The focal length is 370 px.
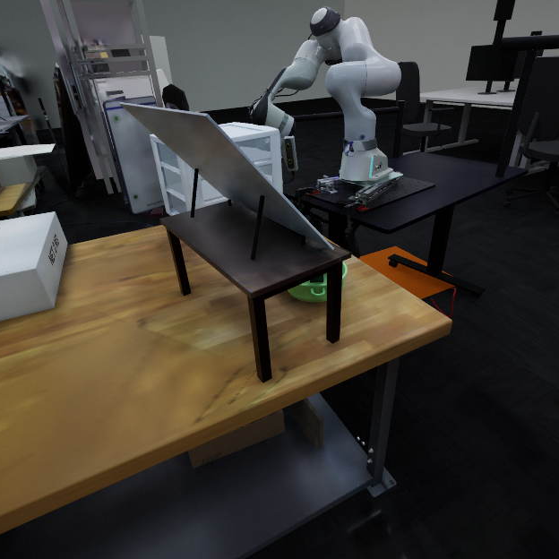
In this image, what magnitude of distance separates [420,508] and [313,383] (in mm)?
792

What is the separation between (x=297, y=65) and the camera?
1.425 m

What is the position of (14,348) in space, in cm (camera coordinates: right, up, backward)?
(-55.2, -14.5, -76.6)

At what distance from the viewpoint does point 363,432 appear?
1356 mm

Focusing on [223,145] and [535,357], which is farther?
[535,357]

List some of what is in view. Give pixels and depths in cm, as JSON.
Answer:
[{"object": "small dark brown table", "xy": [230, 254], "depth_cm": 64.3}, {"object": "whiteboard", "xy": [227, 178], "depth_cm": 65.8}]

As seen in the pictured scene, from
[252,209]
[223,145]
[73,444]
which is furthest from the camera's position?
[252,209]

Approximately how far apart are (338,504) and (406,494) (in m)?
0.219

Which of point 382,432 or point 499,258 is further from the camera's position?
point 499,258

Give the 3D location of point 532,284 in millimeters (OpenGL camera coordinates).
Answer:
(1470, -28, -2118)

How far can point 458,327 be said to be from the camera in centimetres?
183.2

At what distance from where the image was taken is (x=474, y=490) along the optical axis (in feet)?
3.787

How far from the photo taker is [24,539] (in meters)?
1.060

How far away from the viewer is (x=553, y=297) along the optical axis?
1995 mm

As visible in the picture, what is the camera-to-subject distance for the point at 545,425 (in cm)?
133.3

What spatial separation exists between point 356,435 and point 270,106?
1.275 m

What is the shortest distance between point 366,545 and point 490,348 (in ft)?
3.494

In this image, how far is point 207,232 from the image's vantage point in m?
0.735
